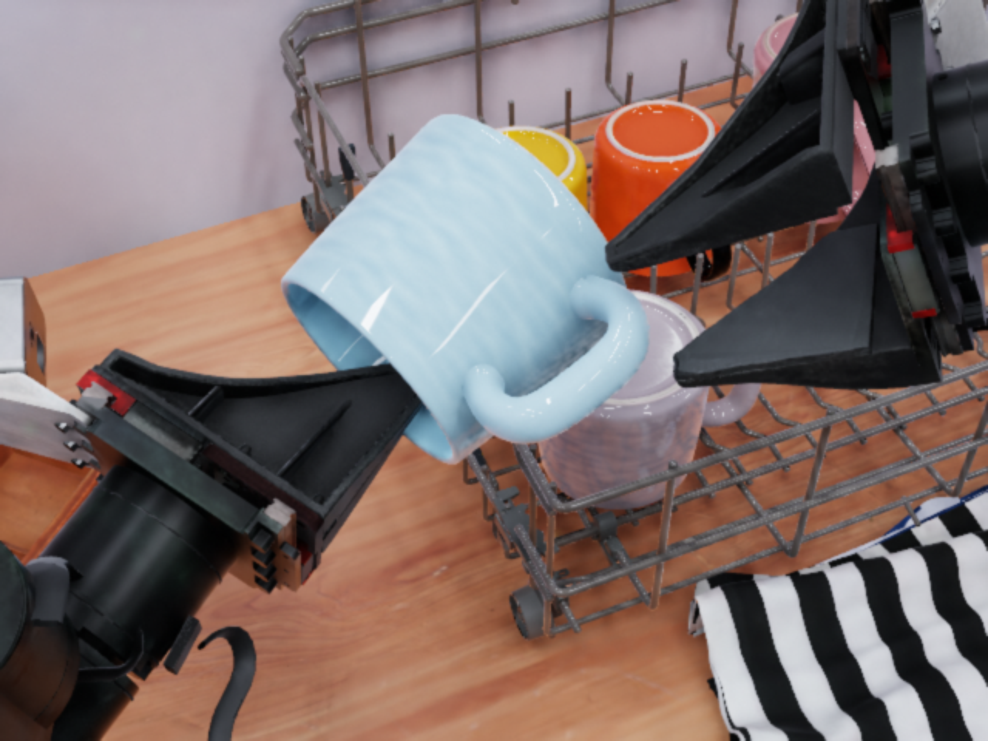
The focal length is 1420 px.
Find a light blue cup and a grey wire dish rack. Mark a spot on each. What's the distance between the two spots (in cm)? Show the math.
Light blue cup: pixel (499, 241), depth ~ 47.1 cm
Grey wire dish rack: pixel (533, 618), depth ~ 77.3 cm
Gap in the image plane ~ 17.8 cm
Depth gap = 77.3 - 47.1 = 30.2 cm
Total distance = sqrt(gap in the image plane**2 + depth gap**2) = sqrt(17.8**2 + 30.2**2) = 35.1 cm
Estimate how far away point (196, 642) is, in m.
0.802
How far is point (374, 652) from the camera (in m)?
0.797
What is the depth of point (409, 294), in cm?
46.6
